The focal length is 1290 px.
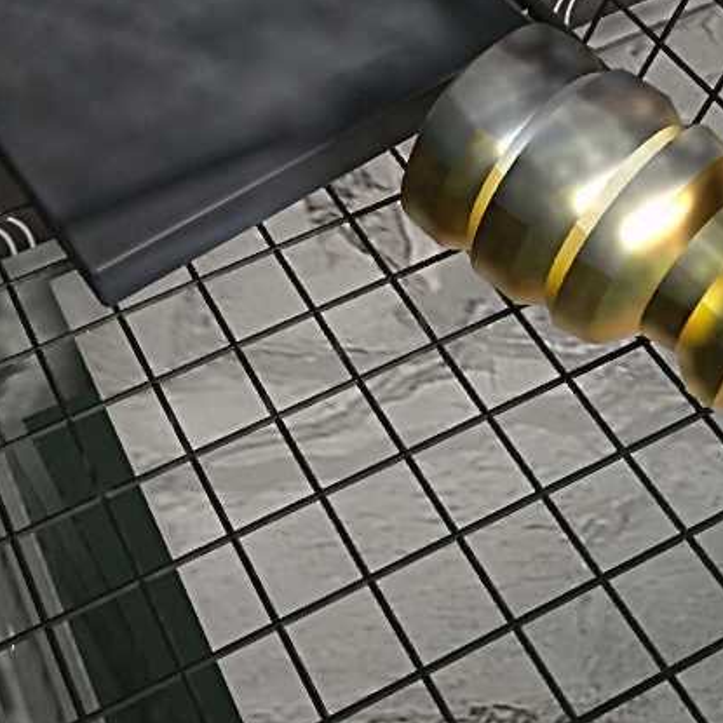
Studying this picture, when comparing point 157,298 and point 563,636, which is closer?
point 157,298

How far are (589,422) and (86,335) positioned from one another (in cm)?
19.4

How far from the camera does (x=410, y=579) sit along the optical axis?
1.444 ft

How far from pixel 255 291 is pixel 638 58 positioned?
206 mm

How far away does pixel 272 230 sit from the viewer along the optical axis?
527 millimetres

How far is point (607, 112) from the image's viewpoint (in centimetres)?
14.4

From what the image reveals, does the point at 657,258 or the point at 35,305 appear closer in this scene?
the point at 657,258

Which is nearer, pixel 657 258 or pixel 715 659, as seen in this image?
pixel 657 258

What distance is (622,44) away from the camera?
57.6 cm

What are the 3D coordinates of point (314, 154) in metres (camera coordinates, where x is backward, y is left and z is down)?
(-0.170, 0.006, -0.027)

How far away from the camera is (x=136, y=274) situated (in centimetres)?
16.4

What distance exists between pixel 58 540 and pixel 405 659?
314 millimetres

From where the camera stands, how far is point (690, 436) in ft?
1.52

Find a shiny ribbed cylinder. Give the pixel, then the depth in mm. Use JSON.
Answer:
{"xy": [581, 218], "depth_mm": 142}

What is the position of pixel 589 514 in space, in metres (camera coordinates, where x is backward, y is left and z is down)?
(-0.449, -0.077, 0.052)

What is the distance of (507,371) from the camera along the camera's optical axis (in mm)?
483

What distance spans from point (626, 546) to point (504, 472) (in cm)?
4.8

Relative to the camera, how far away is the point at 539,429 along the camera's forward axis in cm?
46.9
